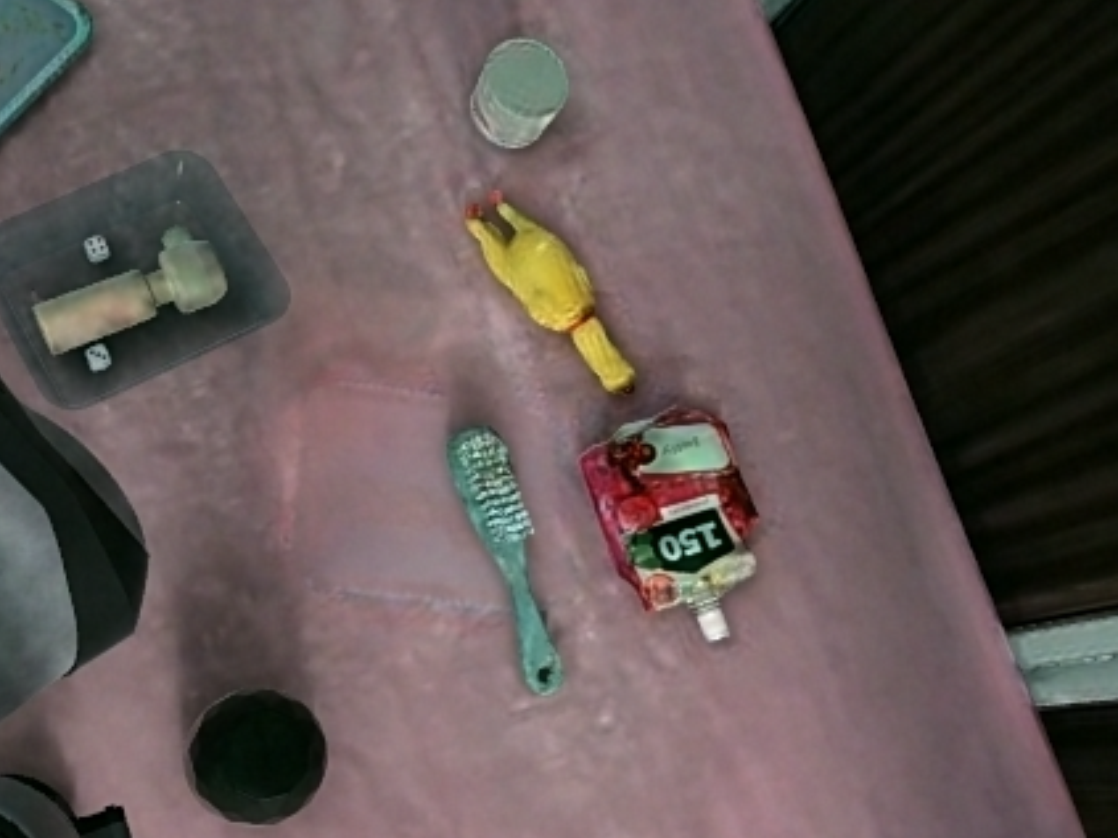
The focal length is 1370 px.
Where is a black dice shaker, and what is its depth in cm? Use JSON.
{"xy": [236, 741], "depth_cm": 69.7}
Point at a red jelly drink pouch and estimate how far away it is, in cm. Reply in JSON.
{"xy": [638, 487], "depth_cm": 81.0}
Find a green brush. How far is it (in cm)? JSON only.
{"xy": [474, 474], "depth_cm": 81.5}
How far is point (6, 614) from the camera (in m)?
0.439
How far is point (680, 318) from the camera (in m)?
0.874
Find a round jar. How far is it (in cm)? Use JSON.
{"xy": [519, 104], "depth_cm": 82.6}
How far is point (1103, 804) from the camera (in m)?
1.006
